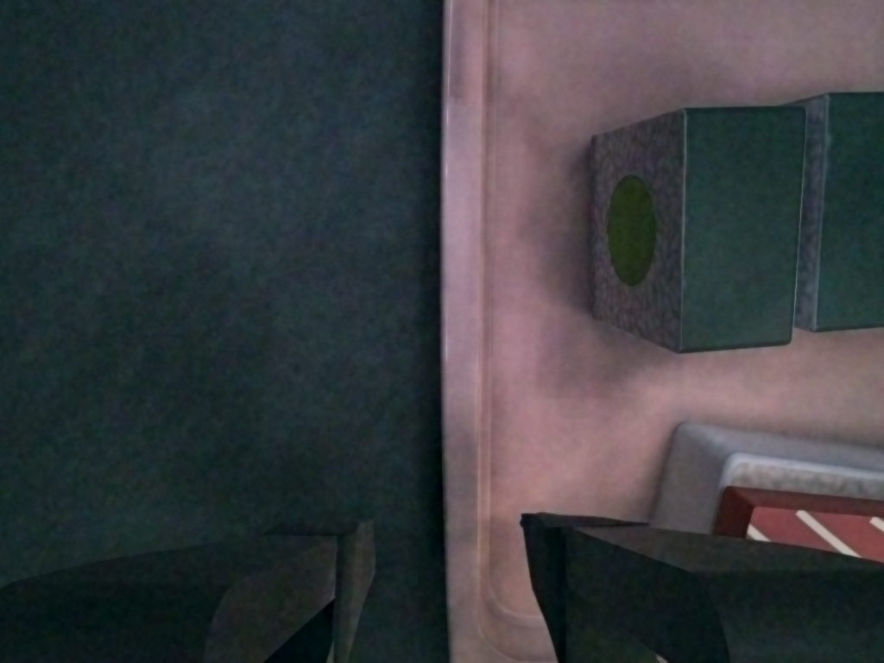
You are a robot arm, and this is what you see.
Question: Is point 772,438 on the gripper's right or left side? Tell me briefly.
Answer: Point 772,438 is positioned to the gripper's right.

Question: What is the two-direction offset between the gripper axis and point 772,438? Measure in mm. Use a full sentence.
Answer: It's 72 millimeters to the right and 12 millimeters up in the gripper's frame.

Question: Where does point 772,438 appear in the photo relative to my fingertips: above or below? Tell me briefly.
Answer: Point 772,438 appears above the fingertips in the photo.

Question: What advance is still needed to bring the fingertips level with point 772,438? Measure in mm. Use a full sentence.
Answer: For the fingertips to be even with point 772,438, the arm must advance 17 millimeters.

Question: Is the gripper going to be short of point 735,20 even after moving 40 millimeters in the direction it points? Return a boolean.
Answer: false

